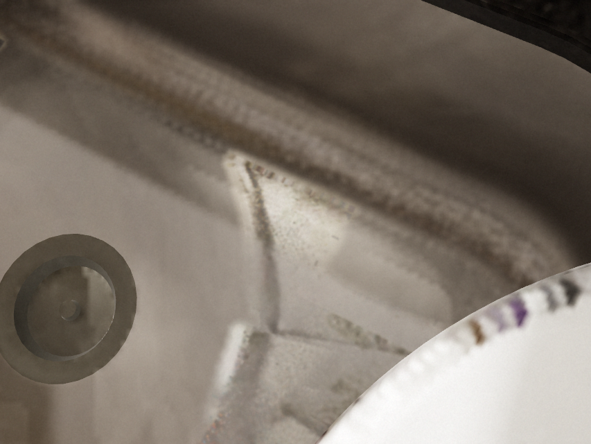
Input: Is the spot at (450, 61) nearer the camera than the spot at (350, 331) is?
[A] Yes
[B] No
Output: [A]
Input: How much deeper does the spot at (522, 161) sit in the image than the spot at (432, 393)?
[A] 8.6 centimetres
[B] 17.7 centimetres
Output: [B]
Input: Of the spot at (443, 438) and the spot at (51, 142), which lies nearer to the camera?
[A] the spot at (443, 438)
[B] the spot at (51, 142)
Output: [A]
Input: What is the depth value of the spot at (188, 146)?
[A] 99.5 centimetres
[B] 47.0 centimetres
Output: [B]
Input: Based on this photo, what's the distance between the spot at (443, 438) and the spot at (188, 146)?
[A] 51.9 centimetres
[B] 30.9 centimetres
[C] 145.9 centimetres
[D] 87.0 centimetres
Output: [B]
